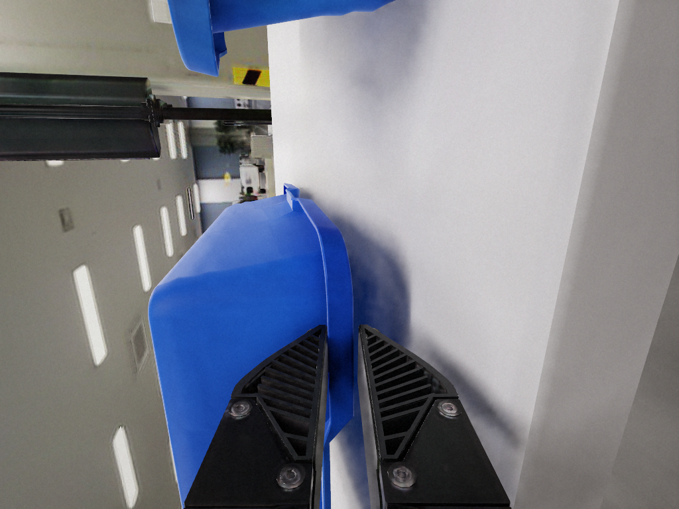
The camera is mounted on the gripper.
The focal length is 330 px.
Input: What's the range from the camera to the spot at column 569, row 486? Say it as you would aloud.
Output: Ninety-six millimetres
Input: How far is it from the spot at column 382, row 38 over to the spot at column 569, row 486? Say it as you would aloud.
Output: One hundred seventy-six millimetres
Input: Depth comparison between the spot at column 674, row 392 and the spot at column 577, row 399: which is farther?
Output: The spot at column 674, row 392
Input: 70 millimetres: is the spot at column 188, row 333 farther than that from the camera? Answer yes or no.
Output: Yes
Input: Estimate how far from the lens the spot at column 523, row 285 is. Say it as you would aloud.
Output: Eighty-two millimetres
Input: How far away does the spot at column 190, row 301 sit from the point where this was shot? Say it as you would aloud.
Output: One hundred twenty-nine millimetres
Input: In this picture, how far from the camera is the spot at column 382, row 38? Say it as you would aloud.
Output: One hundred forty-five millimetres
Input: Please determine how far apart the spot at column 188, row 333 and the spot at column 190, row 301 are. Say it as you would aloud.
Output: Thirteen millimetres
